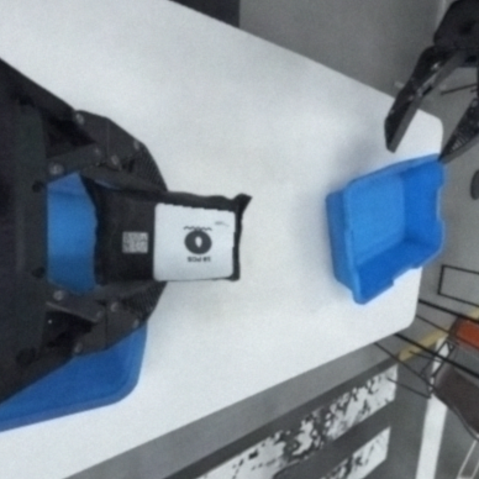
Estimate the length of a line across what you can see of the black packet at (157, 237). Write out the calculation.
Real span: about 11.3 cm
Edges: (94, 231), (239, 247)
Span in the image = sqrt((239 - 94)^2 + (247 - 231)^2) = 146 px
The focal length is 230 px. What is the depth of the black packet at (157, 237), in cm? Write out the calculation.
Distance from the camera = focal length * real span / span in the image = 230 * 11.3 / 146 = 17.8 cm
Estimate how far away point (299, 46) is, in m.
1.221
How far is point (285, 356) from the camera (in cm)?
47.1
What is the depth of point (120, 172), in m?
0.123
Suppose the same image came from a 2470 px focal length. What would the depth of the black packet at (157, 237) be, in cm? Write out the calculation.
Distance from the camera = focal length * real span / span in the image = 2470 * 11.3 / 146 = 191.2 cm
